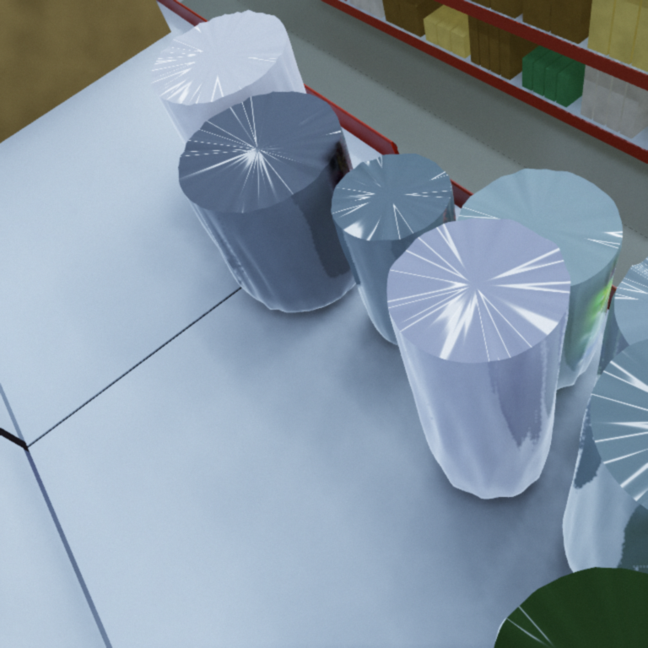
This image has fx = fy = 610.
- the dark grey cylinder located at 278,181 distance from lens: 20in
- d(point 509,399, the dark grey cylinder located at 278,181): 11in
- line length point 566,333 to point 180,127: 17in
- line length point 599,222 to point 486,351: 7in
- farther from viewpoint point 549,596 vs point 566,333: point 566,333
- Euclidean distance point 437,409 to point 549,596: 5in
